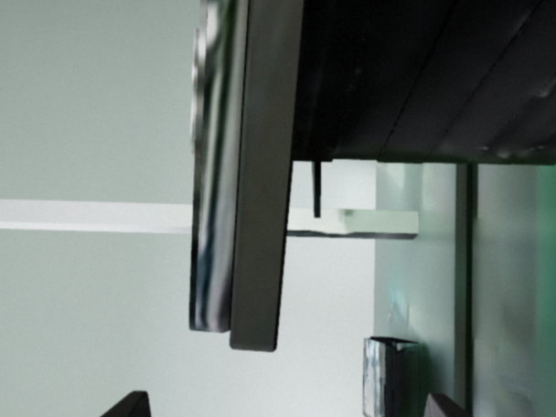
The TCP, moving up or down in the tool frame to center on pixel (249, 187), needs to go 2.4 centimeters up.
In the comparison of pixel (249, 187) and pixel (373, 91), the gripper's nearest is pixel (249, 187).
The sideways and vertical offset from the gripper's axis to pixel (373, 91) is 3.9 centimeters to the right and 2.2 centimeters up.
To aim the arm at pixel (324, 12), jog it 1.3 centimeters to the right and 5.9 centimeters up.
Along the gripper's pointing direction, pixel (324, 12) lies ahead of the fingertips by 13.7 centimeters.
